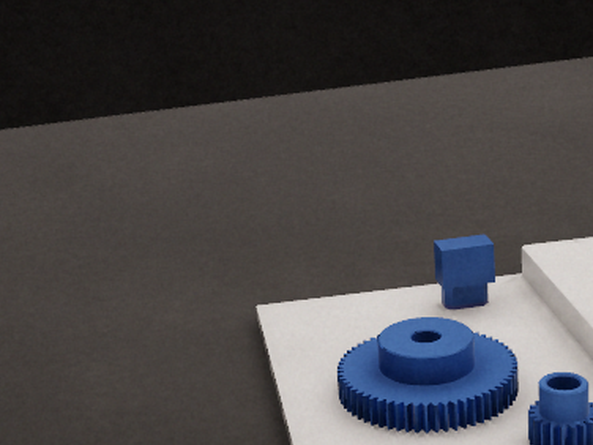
Q: So how far away from us is the large blue gear at (442,382) in this picture?
A: 426 millimetres
B: 269 millimetres
C: 676 millimetres
A: A: 426 millimetres
Q: Estimate the camera's range to point (413,387).
A: 792 millimetres
B: 426 millimetres
A: B: 426 millimetres
Q: Give the 3D distance separating point (275,420) and the large blue gear at (442,382).
A: 61 millimetres
B: 113 millimetres
C: 18 millimetres
D: 33 millimetres
A: A: 61 millimetres
Q: What depth would a depth sensor at the camera report for point (295,368)?
A: 470 millimetres
B: 238 millimetres
C: 121 millimetres
A: A: 470 millimetres
Q: what depth is point (204,311) at
A: 332 millimetres
B: 543 millimetres
A: B: 543 millimetres
